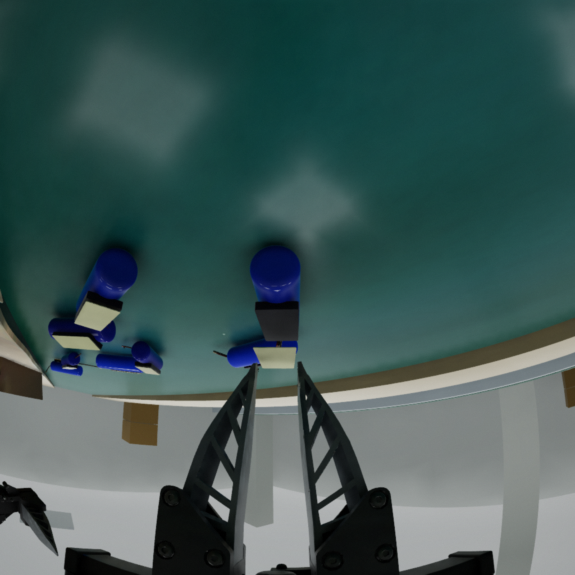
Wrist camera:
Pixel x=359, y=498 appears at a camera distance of 74 millimetres.
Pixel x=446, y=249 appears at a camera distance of 106 millimetres.
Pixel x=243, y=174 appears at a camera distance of 74 millimetres.
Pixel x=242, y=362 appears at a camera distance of 219 millimetres.
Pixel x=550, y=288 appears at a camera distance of 142 millimetres.
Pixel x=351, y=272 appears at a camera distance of 124 millimetres.
